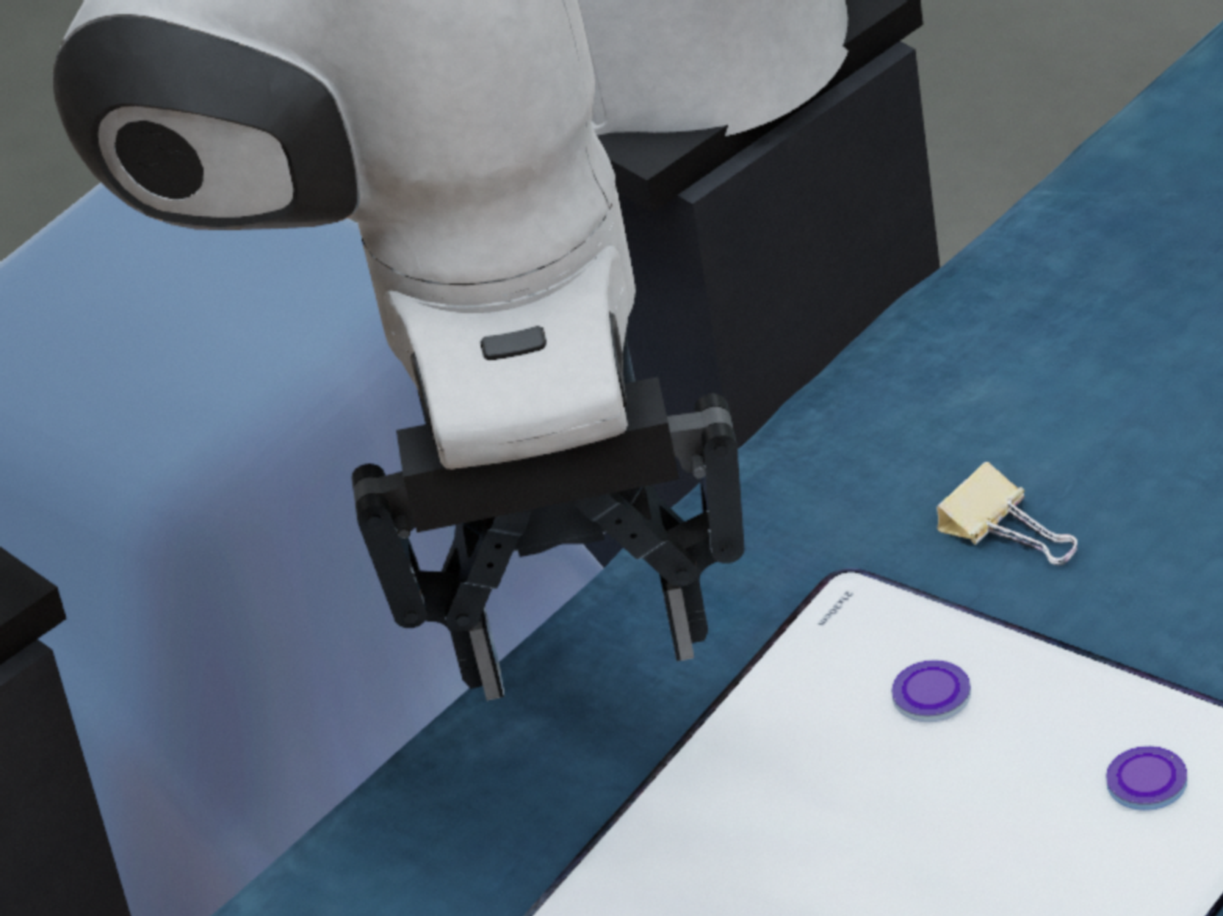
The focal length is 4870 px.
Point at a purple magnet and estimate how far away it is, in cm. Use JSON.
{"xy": [1156, 785], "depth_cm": 182.5}
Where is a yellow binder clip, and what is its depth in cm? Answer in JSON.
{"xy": [965, 515], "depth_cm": 194.6}
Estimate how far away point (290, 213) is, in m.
1.600
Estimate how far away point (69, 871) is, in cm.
203.1
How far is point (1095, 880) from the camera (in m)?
1.802
